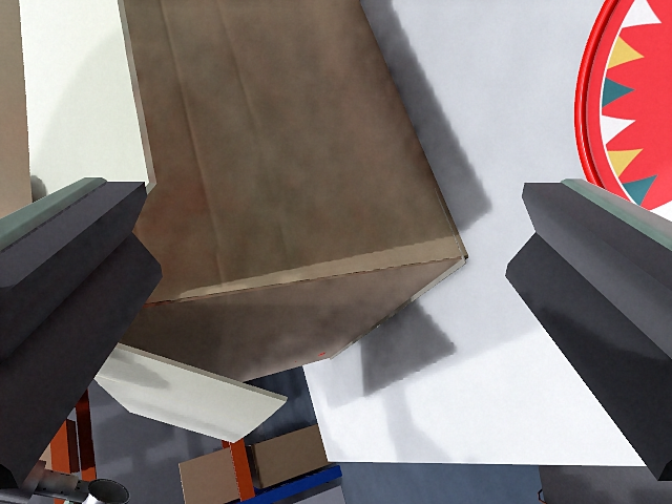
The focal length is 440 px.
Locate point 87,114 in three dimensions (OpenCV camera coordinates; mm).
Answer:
(-188, -104, 331)

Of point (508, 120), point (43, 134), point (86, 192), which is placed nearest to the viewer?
point (86, 192)

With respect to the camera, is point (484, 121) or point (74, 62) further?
point (484, 121)

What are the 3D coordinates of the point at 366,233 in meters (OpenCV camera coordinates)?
(0.038, -0.022, 0.533)

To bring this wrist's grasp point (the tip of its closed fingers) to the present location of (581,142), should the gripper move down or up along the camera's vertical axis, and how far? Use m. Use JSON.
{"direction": "up", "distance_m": 0.072}

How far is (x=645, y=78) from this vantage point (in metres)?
0.28

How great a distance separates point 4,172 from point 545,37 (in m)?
0.95

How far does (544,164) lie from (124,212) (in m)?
0.45

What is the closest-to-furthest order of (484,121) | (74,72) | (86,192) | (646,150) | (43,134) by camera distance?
(86,192), (646,150), (74,72), (43,134), (484,121)

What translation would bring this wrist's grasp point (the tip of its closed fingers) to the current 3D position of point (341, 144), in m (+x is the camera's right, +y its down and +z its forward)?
(0.008, -0.133, 0.478)

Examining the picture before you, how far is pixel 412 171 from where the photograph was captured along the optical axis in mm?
601

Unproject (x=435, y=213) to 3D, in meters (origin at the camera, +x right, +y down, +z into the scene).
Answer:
(0.132, -0.051, 0.583)

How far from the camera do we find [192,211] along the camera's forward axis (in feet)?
1.55

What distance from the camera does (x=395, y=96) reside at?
0.66m

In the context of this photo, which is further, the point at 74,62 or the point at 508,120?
the point at 508,120

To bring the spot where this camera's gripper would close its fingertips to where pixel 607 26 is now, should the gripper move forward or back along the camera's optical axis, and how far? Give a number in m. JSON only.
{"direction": "forward", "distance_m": 0.198}

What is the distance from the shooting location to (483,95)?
1.651 feet

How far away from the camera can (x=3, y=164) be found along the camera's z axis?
82.9 centimetres

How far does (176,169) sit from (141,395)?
13.32 inches

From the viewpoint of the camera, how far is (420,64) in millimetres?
602

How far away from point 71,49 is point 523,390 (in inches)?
22.74

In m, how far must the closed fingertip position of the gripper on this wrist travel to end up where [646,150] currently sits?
0.29

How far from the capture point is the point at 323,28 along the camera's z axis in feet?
2.19

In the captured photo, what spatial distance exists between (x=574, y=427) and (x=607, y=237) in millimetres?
486

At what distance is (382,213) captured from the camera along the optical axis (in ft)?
1.82

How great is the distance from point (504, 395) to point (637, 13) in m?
0.43

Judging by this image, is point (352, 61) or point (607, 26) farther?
point (352, 61)
